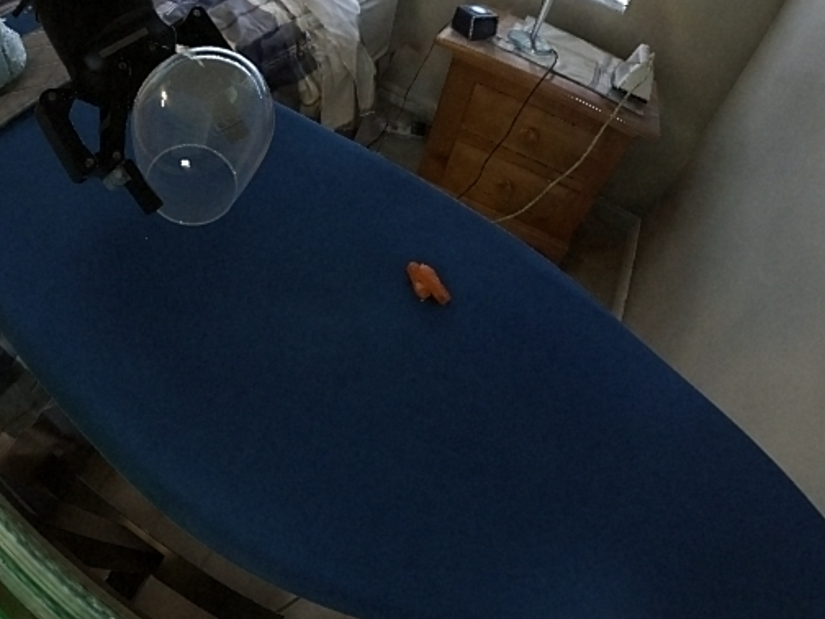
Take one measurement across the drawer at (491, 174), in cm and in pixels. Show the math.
True size ~ 37.2 cm
Endpoints: (450, 156), (559, 205)
Size in pixels = sqrt((559 - 450)**2 + (205 - 156)**2) = 120 px
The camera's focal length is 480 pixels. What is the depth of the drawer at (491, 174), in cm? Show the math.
Distance from the camera = focal length * true size / size in pixels = 480 * 37.2 / 120 = 148.8 cm
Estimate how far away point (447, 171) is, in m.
1.528
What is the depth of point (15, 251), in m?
0.299
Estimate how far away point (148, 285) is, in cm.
31.6
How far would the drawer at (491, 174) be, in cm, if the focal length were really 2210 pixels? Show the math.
Distance from the camera = focal length * true size / size in pixels = 2210 * 37.2 / 120 = 685.1 cm
